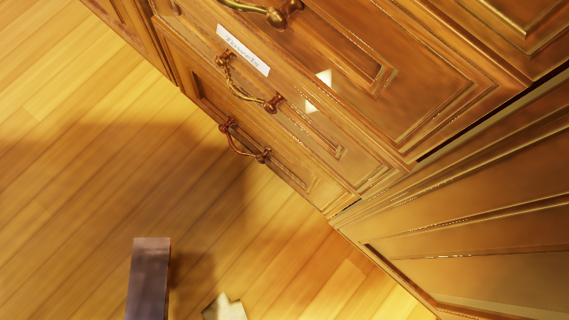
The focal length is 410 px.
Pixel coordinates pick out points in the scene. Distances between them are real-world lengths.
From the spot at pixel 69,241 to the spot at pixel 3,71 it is 414 mm.
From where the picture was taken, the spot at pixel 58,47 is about 937 mm away.
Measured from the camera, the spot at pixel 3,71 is 915 mm away.
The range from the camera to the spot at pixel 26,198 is 852 mm.
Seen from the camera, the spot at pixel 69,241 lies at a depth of 838 mm.
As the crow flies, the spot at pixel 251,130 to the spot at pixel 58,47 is 584 mm.
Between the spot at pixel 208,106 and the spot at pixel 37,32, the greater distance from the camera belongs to the spot at pixel 37,32.
